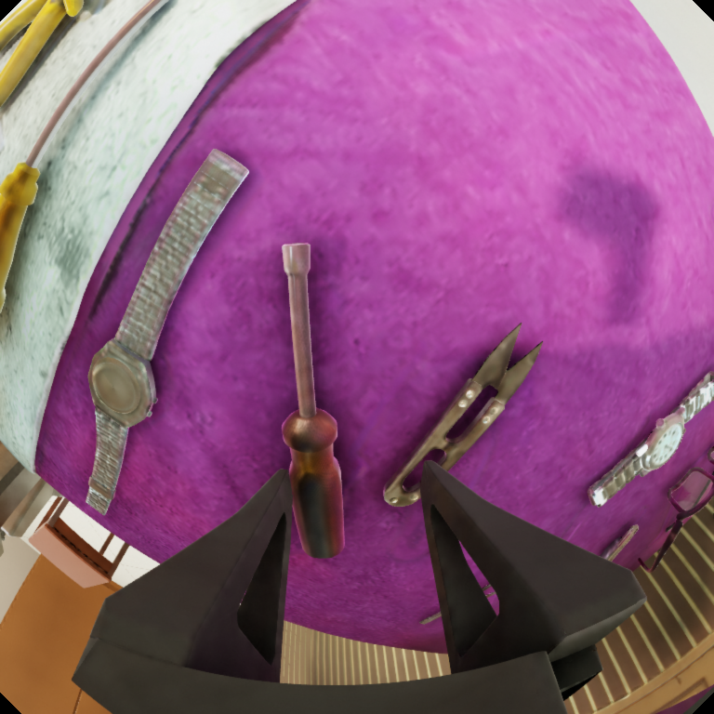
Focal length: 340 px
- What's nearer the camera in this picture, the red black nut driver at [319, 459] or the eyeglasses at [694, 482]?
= red black nut driver
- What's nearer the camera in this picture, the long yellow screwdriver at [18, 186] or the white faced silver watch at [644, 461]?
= long yellow screwdriver
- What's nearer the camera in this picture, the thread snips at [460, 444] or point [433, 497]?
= point [433, 497]
